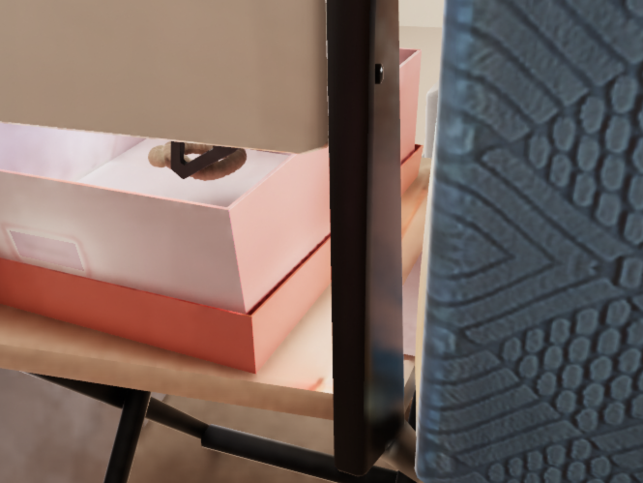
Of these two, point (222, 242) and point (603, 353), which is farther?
point (222, 242)

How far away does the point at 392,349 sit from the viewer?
0.47 metres

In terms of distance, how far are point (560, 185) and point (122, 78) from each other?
0.21 m

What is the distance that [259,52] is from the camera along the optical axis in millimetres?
372

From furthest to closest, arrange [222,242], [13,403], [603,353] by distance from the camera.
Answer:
[13,403]
[222,242]
[603,353]

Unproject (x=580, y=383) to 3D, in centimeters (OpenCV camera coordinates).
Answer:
(11.7, 6.4, 38.0)

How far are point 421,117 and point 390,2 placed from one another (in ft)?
5.71

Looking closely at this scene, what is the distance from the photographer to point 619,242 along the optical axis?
1.100 feet

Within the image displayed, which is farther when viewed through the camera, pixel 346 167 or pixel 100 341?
pixel 100 341

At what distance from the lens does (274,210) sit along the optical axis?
524 mm

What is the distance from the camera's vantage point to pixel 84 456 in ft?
3.20

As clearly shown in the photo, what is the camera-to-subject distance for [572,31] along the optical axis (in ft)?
0.97

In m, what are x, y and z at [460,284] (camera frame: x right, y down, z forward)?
(0.061, 0.019, 0.371)

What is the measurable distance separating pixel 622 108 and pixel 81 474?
836mm

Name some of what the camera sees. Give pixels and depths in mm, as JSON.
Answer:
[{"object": "coral box lid", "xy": [131, 317], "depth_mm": 560}]

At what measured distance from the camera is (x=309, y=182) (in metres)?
0.56

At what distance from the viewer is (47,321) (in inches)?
23.53

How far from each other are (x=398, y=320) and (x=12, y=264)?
0.932 ft
